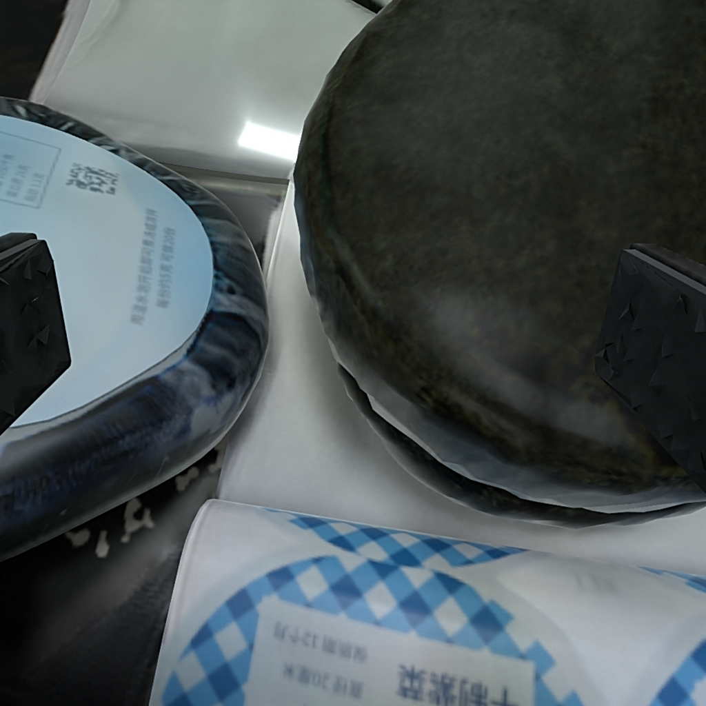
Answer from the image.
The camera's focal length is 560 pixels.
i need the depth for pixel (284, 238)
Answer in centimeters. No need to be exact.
28 centimeters.

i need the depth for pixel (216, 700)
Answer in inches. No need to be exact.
7 inches.

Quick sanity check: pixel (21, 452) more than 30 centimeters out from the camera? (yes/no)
No.

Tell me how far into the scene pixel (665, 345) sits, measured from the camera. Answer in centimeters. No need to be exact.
8 centimeters.

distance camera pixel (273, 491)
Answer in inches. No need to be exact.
9 inches.

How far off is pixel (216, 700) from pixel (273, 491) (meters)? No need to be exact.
0.08 meters.

